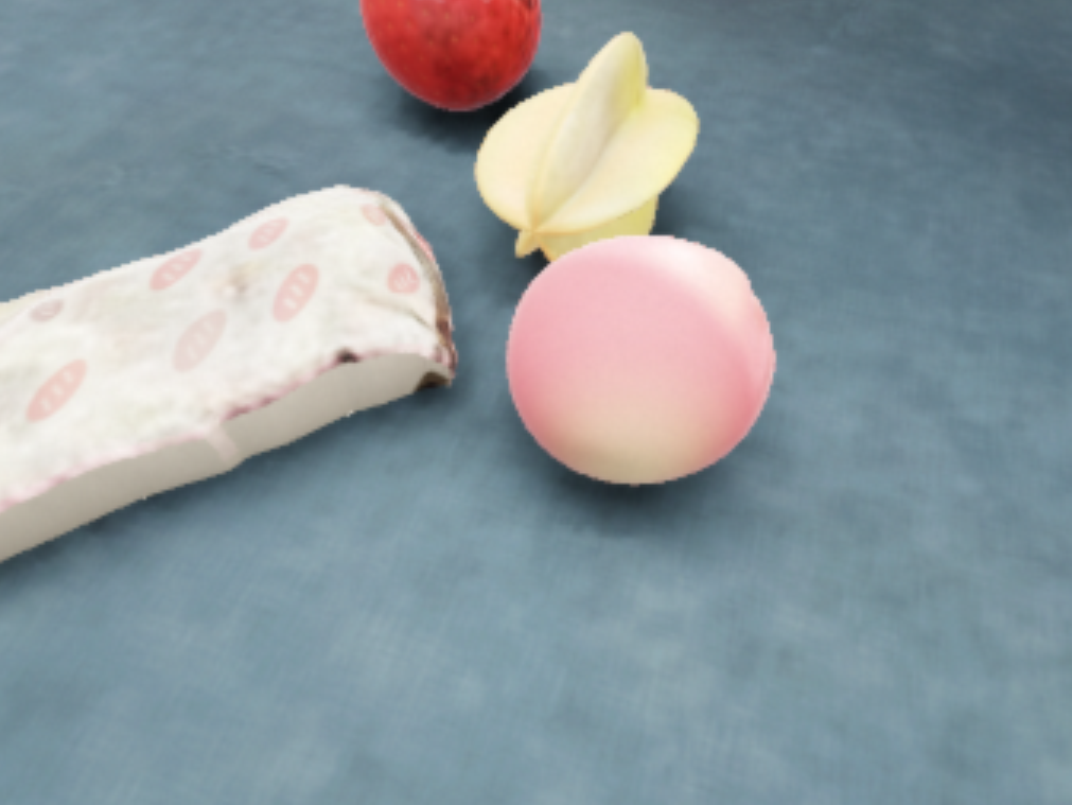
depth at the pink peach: 0.159 m
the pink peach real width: 0.069 m
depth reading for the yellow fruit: 0.199 m
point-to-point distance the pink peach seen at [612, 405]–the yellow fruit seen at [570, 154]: 0.086 m
